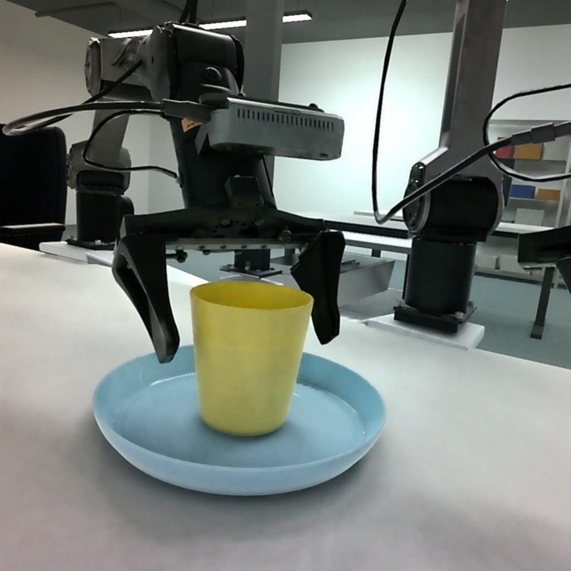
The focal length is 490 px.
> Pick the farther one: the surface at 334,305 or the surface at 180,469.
the surface at 334,305
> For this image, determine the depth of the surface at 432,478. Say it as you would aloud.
two hundred seventy-eight millimetres
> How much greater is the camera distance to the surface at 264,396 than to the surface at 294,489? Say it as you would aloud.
thirty-eight millimetres
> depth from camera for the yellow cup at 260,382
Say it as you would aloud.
two hundred eighty-four millimetres
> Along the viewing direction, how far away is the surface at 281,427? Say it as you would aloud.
three hundred fifteen millimetres
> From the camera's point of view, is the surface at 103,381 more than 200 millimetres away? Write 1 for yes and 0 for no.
1
